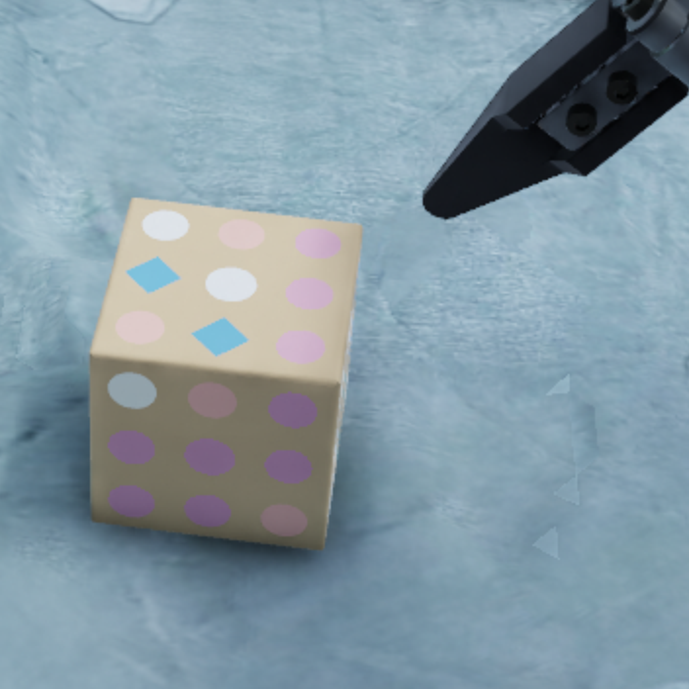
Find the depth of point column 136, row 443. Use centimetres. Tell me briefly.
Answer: I'd estimate 49.4 cm.
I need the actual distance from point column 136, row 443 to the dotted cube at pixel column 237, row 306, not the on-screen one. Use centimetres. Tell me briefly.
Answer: Around 3.9 cm.
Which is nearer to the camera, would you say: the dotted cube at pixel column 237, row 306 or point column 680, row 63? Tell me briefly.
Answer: Going with point column 680, row 63.
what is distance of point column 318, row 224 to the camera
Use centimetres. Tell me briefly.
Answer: Point column 318, row 224 sits about 51.5 cm away.
